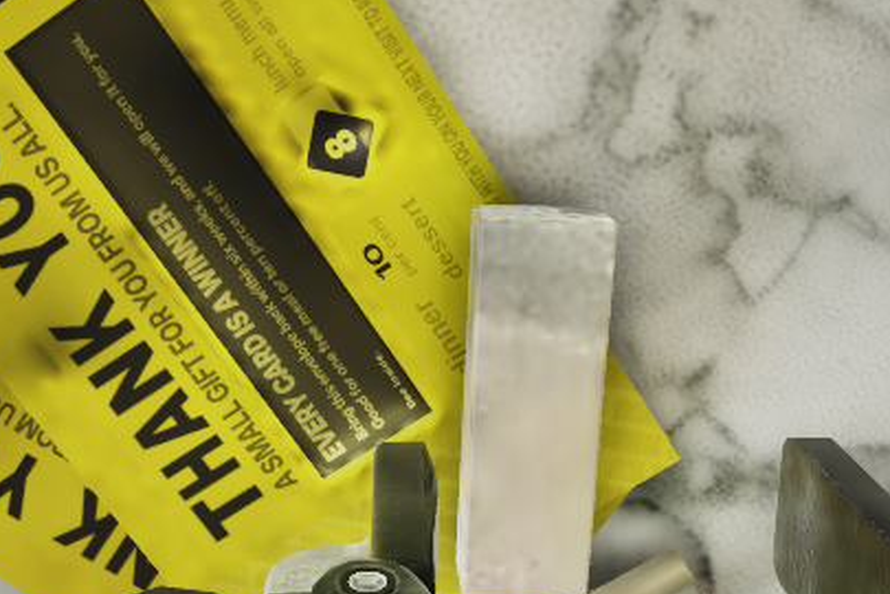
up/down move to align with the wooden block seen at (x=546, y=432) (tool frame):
down: 1.1 centimeters
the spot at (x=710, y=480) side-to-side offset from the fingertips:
right: 3.8 centimeters
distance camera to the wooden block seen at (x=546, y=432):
21.9 centimeters
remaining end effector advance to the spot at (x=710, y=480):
6.9 centimeters
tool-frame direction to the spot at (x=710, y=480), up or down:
down
